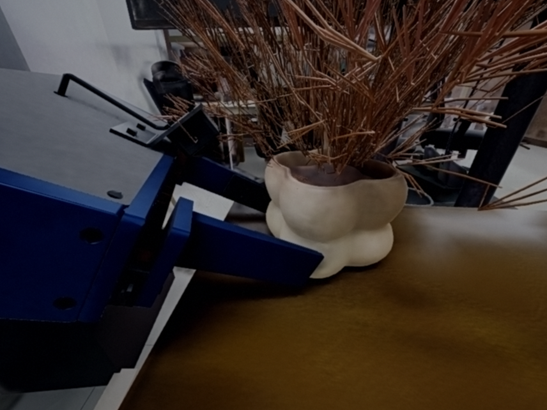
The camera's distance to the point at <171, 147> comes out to 13 centimeters.
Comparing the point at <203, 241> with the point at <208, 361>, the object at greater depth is the point at <208, 361>.
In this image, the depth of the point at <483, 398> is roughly 11 centimeters.
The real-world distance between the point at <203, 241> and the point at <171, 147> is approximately 7 centimeters.
